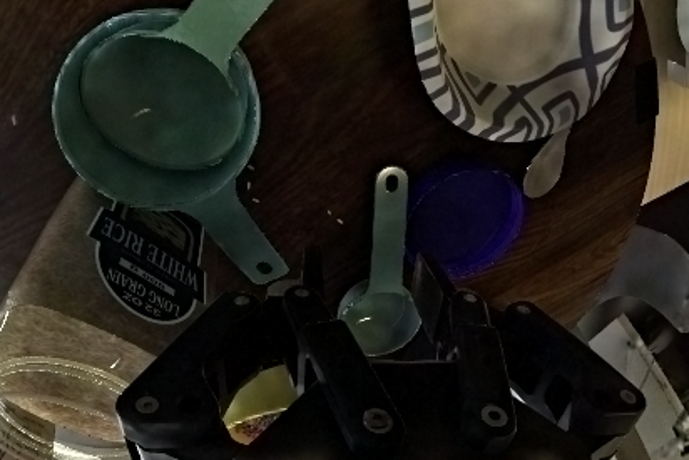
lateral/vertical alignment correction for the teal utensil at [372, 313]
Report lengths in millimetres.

Right by 27 mm; down by 100 mm.

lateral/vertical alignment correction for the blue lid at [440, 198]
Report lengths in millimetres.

Right by 65 mm; up by 3 mm.

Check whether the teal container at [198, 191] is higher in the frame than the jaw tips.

Yes.

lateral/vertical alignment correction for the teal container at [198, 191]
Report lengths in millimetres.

Left by 78 mm; up by 26 mm.

